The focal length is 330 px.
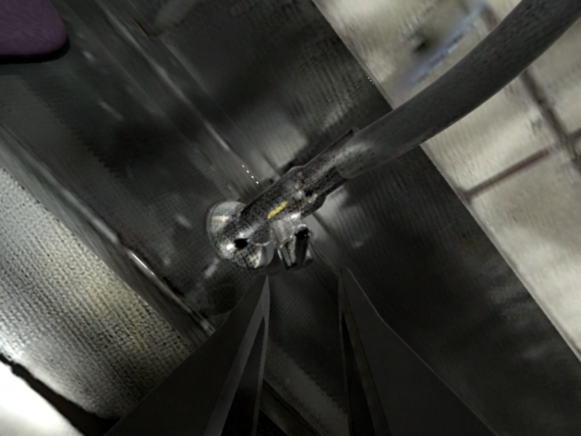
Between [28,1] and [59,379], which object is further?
[59,379]

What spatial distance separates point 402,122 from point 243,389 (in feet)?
0.390

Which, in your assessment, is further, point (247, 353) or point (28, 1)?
point (28, 1)

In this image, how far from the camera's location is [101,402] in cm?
21.6

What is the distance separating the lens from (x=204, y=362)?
7.6 cm

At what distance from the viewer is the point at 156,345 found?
0.194 meters

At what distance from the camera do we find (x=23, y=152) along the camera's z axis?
15.4cm

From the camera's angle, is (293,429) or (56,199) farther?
(293,429)

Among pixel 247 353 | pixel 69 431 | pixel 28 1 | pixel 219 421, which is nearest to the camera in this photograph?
pixel 219 421

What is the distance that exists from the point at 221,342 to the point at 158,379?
0.513 feet

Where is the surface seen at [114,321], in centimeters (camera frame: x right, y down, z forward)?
(-10.0, 5.9, 19.5)

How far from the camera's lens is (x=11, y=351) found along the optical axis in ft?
0.672

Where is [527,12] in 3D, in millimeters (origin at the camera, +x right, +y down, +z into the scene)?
(82, -71, 108)

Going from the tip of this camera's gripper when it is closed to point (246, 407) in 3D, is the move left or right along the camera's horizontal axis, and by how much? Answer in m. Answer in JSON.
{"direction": "left", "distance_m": 0.018}

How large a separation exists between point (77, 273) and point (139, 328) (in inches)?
1.75

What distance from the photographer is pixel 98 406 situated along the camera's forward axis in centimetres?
21.6

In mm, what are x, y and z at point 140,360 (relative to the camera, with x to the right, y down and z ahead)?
(-90, 86, 205)

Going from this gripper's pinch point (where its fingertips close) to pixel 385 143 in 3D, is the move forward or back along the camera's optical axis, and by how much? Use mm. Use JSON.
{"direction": "forward", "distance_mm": 22}

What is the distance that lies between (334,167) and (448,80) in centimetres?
6.4

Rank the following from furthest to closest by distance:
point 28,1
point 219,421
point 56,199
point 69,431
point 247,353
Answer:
point 69,431 > point 28,1 > point 56,199 > point 247,353 > point 219,421

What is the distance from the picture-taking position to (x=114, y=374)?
215 mm

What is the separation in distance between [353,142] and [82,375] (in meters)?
0.216

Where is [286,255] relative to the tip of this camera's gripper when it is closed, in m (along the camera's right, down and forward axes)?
(-0.007, -0.003, 0.061)

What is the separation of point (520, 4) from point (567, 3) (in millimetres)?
14

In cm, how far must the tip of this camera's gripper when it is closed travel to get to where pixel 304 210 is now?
6.6

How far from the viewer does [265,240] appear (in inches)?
8.06

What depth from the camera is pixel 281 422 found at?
0.190 metres
